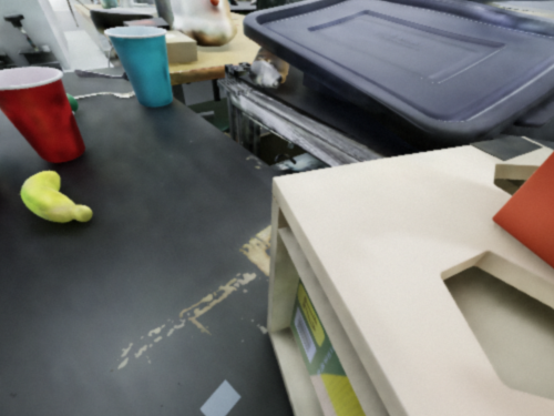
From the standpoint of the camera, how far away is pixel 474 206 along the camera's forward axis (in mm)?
84

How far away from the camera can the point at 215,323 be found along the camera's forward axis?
0.19 metres

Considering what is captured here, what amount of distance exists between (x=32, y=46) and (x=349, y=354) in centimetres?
120.0

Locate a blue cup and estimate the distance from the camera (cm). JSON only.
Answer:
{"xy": [146, 48], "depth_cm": 40.1}

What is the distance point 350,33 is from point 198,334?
0.41 meters

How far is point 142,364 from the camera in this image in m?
0.17

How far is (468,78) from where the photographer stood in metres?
0.24

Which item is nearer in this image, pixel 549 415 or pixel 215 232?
pixel 549 415

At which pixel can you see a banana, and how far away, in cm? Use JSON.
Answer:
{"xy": [47, 185], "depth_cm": 25.4}

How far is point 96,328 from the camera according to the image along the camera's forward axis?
180mm

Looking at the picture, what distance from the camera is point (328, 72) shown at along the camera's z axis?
0.822 ft

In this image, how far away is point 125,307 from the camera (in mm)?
192

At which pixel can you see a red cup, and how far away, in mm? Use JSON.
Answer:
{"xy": [42, 122], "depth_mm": 287}

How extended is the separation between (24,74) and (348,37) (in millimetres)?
413

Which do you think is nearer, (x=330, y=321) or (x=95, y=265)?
(x=330, y=321)

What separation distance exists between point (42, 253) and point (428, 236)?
11.84 inches

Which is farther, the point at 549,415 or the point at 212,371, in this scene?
the point at 212,371

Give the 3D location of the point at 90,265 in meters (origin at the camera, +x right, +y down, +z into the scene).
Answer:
(-0.164, 0.051, 0.218)

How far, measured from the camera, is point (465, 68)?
0.862 feet

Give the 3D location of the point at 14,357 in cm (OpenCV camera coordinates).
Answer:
(-17.4, 9.9, 16.5)
